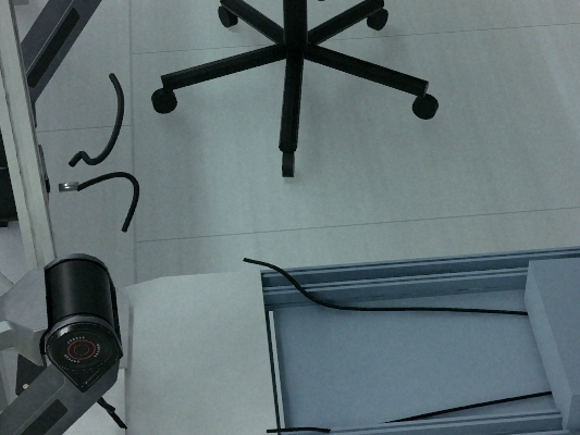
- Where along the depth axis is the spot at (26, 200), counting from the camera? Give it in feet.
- 5.1 feet
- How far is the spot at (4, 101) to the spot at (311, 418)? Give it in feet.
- 1.8 feet
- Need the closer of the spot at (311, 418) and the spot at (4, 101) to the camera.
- The spot at (4, 101)
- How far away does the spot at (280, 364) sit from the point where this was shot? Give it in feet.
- 5.9 feet
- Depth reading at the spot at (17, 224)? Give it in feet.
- 6.4 feet
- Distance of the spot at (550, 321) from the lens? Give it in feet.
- 5.7 feet
